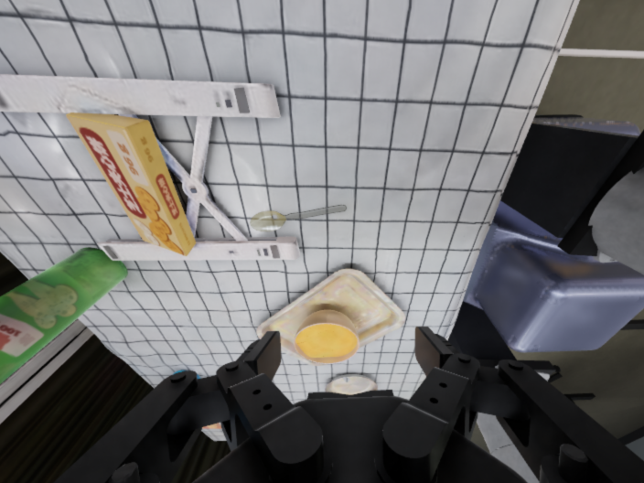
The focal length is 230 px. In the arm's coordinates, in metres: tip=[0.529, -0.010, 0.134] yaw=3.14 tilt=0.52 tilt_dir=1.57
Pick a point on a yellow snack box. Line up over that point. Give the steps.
Yellow snack box: at (128, 166)
Going straight down, the gripper lands at: (344, 210)
Error right in the picture ≈ -0.224 m
Error up in the picture ≈ 0.073 m
Picture right, in the arm's axes = (cos(yaw), sin(yaw)) = (cos(3.14), sin(3.14)) = (-1.000, 0.002)
Picture up, in the arm's axes = (-sin(yaw), cos(yaw)) = (-0.002, -1.000)
Move = error right * picture right + error up * picture up = -0.224 * (-1.000, 0.002) + 0.073 * (-0.002, -1.000) = (0.224, -0.073) m
Target = tip + move = (0.529, -0.010) + (0.224, -0.073) = (0.753, -0.083) m
Distance to move = sqrt(0.224^2 + (-0.073)^2) = 0.236 m
Lined up to begin with (within 0.02 m)? 0.236 >= 0.02, so no
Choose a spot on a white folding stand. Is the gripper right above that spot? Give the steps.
White folding stand: at (91, 92)
Going straight down, the gripper lands at: (344, 210)
Error right in the picture ≈ -0.242 m
Error up in the picture ≈ 0.134 m
Picture right, in the arm's axes = (cos(yaw), sin(yaw)) = (cos(3.14), sin(3.14)) = (-1.000, 0.002)
Picture up, in the arm's axes = (-sin(yaw), cos(yaw)) = (-0.002, -1.000)
Move = error right * picture right + error up * picture up = -0.242 * (-1.000, 0.002) + 0.134 * (-0.002, -1.000) = (0.242, -0.134) m
Target = tip + move = (0.529, -0.010) + (0.242, -0.134) = (0.771, -0.144) m
Distance to move = sqrt(0.242^2 + (-0.134)^2) = 0.277 m
Lined up (within 0.02 m)? 0.277 >= 0.02, so no
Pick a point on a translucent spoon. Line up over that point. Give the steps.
Translucent spoon: at (266, 220)
Going straight down, the gripper lands at: (344, 210)
Error right in the picture ≈ -0.108 m
Error up in the picture ≈ -0.009 m
Picture right, in the arm's axes = (cos(yaw), sin(yaw)) = (cos(3.14), sin(3.14)) = (-1.000, 0.002)
Picture up, in the arm's axes = (-sin(yaw), cos(yaw)) = (-0.002, -1.000)
Move = error right * picture right + error up * picture up = -0.108 * (-1.000, 0.002) + (-0.009) * (-0.002, -1.000) = (0.108, 0.009) m
Target = tip + move = (0.529, -0.010) + (0.108, 0.009) = (0.637, -0.001) m
Distance to move = sqrt(0.108^2 + 0.009^2) = 0.108 m
Lined up to begin with (within 0.02 m)? 0.108 >= 0.02, so no
